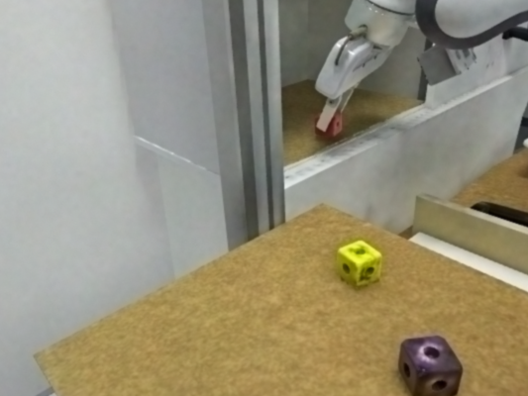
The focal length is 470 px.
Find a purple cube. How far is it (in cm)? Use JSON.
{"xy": [420, 373], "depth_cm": 35.7}
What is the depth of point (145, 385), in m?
0.413
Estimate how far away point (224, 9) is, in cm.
48.8
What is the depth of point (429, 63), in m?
0.659
